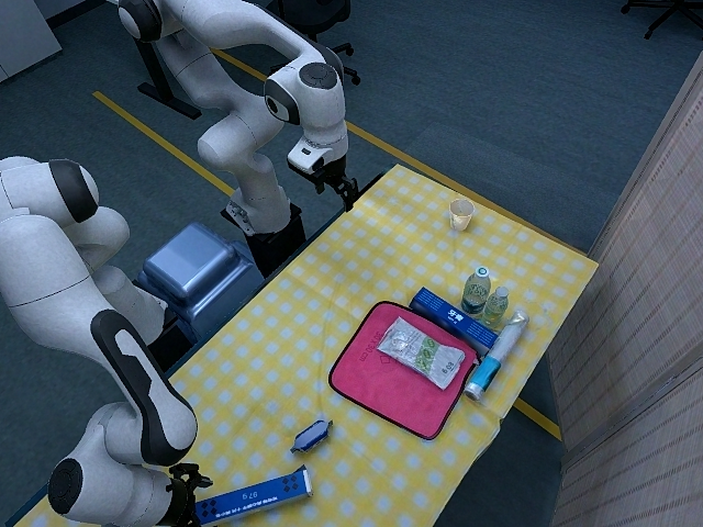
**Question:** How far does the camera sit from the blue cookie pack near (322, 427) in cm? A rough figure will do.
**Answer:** 108

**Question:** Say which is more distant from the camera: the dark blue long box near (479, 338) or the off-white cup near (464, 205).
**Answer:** off-white cup

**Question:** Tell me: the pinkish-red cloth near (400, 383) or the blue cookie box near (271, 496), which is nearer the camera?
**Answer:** blue cookie box

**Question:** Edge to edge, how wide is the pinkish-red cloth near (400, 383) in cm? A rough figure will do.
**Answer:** 31

